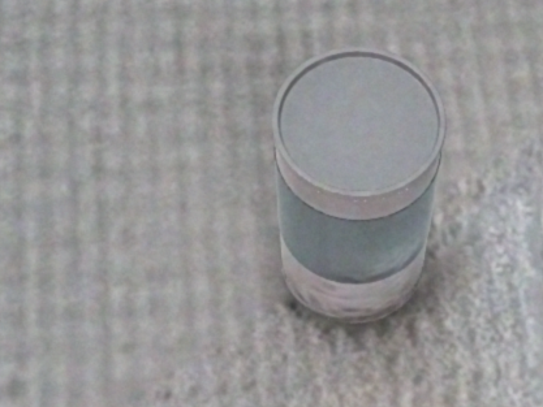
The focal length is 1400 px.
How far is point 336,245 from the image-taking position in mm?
348

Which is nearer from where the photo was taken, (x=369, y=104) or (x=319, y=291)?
(x=369, y=104)

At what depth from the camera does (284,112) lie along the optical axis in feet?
1.106

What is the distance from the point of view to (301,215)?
0.345 m

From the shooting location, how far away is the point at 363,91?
339 mm

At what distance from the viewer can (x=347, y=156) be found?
33.1 centimetres

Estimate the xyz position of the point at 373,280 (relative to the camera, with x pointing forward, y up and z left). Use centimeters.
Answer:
(36.6, -2.0, -2.7)

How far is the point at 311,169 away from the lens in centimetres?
32.9

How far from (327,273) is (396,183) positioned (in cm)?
4.8

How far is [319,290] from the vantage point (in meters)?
0.377

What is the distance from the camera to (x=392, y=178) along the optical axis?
328 millimetres

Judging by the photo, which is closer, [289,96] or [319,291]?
[289,96]

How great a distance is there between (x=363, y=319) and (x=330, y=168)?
0.072 metres

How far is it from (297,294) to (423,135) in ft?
0.253

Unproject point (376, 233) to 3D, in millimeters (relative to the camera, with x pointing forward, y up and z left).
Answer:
(342, -7, -26)
